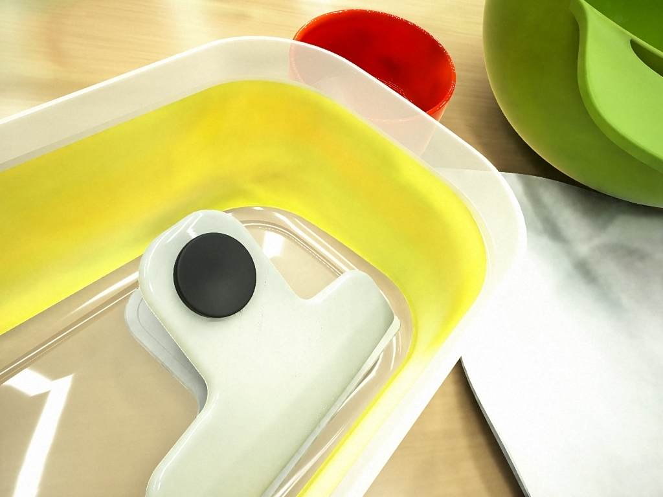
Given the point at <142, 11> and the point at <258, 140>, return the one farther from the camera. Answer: The point at <142, 11>
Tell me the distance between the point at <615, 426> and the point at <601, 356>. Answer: 2.9 centimeters
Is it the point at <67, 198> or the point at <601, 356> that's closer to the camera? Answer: The point at <67, 198>
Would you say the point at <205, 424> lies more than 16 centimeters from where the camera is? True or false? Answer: False
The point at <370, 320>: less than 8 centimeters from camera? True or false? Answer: False
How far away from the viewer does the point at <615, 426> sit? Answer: 17.3 centimeters
